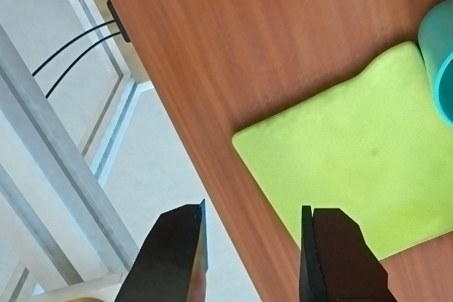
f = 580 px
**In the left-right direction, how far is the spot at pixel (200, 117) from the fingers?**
2.5 cm left

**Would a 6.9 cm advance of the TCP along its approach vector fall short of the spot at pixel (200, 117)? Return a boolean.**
true

